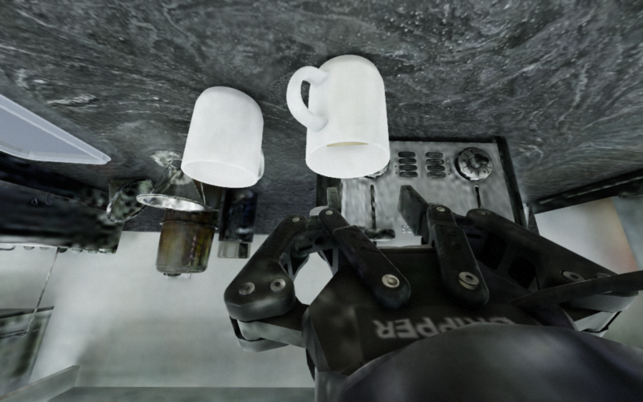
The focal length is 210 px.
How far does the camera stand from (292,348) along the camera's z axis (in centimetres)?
60.3

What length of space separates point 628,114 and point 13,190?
0.955m

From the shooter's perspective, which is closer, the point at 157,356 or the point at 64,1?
the point at 64,1

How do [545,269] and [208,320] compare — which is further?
[208,320]

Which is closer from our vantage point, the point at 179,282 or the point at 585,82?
the point at 585,82

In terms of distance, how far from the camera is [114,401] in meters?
0.504

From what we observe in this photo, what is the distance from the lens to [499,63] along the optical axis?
20.0 centimetres

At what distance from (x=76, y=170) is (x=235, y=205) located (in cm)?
33.2

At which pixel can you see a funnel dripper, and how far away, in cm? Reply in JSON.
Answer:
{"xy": [176, 184], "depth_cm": 38.0}

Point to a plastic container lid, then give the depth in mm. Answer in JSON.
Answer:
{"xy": [17, 121], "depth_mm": 298}

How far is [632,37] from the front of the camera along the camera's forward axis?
0.575 feet

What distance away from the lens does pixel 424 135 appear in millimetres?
315

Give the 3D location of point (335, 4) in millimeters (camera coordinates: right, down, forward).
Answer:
(10, -144, 157)

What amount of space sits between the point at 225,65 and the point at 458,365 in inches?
10.29

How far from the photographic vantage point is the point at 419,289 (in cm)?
7.4

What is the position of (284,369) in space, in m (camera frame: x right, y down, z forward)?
(-0.101, 0.463, 0.589)

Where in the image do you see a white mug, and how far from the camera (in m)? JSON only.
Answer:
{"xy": [237, 153], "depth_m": 0.215}

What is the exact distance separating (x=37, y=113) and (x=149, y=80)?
20.2cm

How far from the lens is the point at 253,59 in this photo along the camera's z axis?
0.202 metres

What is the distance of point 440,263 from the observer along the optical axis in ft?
0.267
